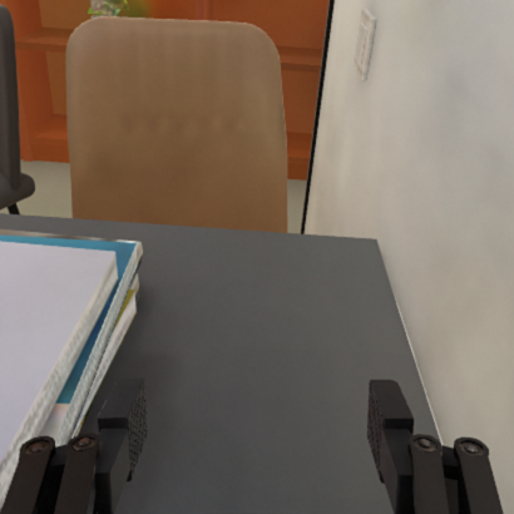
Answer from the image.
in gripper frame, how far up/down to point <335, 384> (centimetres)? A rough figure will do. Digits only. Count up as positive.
-14

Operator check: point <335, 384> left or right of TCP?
right

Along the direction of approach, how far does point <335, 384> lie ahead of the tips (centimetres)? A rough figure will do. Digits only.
24

